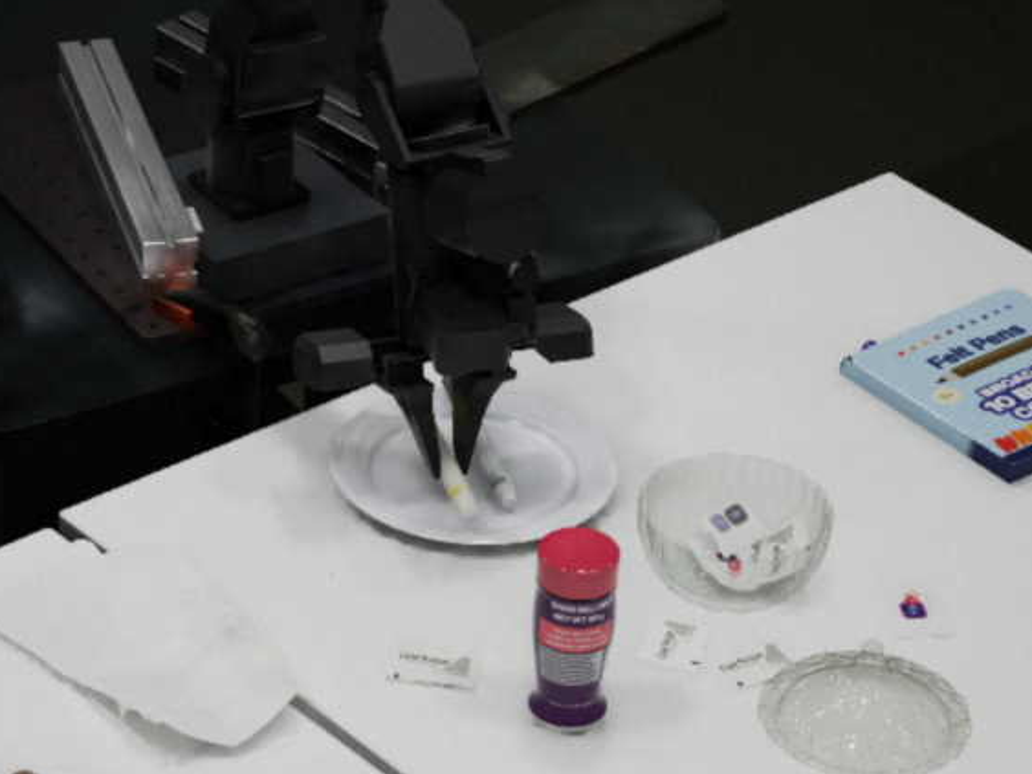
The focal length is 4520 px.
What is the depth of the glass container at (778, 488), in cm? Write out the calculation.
True size ~ 12.0 cm
Opposite edges: (637, 533), (830, 533)
Apparent size = 830 - 637 = 193 px
Distance from the camera = focal length * true size / apparent size = 4520 * 12.0 / 193 = 281.0 cm
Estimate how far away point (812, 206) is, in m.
3.282
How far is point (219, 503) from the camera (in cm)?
293.3
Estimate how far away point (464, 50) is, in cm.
284.6
